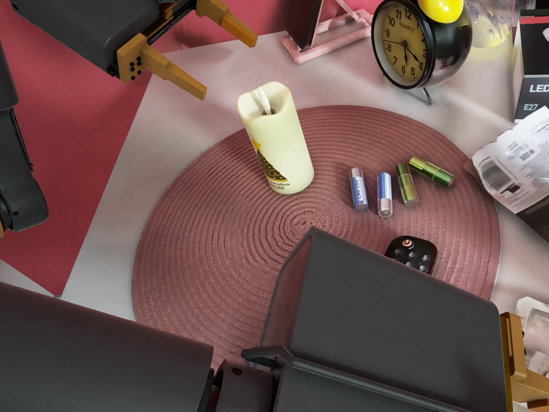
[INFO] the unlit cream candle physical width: 5 cm
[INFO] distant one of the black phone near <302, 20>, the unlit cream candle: the black phone
